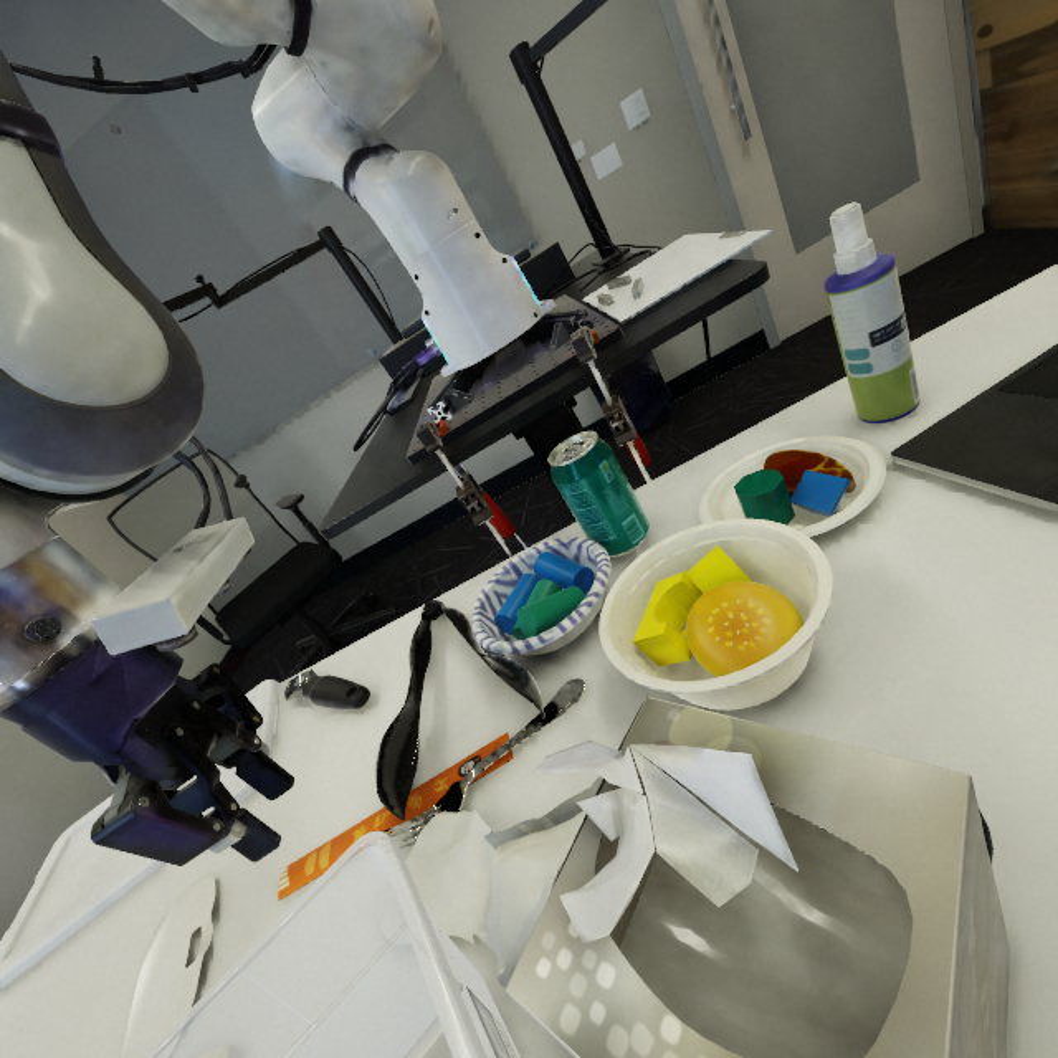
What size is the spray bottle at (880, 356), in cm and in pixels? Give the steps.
Real size ≈ 15.3 cm
Edge pixels: (854, 251), (896, 419)
Size in the image = √((896 − 854)² + (419 − 251)²) = 173 px
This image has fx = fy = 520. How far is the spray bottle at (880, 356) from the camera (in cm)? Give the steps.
Distance = focal length × real size / size in the image = 520 × 15.3 / 173 = 46.0 cm
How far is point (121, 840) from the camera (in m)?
0.270
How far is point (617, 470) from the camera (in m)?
0.495
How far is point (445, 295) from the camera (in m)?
0.658
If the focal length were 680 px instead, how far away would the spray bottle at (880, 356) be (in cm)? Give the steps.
Distance = focal length × real size / size in the image = 680 × 15.3 / 173 = 60.1 cm
